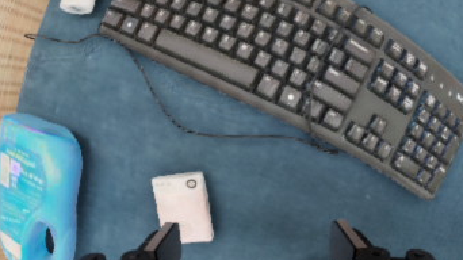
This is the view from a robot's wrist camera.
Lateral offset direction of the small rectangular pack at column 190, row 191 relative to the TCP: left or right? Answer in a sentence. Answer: It's left for the small rectangular pack at column 190, row 191.
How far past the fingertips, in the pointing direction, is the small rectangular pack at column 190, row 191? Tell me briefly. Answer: Around 111 mm to go.
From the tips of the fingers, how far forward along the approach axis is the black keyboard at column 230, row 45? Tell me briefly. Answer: About 115 mm, forward only.
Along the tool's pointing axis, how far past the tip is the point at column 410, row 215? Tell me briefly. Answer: Approx. 136 mm.
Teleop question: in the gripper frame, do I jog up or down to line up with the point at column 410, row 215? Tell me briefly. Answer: It's down.
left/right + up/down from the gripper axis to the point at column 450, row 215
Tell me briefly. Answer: Move the gripper 266 mm right and 53 mm down.
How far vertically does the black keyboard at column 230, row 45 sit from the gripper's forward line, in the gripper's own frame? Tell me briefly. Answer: Roughly 136 mm up.
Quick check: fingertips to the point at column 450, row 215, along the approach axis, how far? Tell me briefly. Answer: 136 mm.
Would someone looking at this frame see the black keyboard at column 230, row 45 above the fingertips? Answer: Yes.
